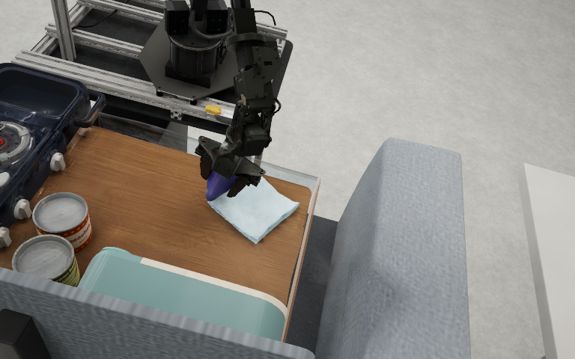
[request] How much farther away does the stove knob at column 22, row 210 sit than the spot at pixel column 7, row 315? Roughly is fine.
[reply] 33 cm.
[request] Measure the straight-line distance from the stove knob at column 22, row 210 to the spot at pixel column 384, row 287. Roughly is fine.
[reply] 50 cm.
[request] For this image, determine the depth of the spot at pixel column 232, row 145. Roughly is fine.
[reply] 62 cm.
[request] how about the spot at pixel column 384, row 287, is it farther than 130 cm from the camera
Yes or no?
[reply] No.
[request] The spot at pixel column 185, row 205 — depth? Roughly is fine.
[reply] 75 cm.
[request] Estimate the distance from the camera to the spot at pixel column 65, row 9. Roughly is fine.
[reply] 91 cm.
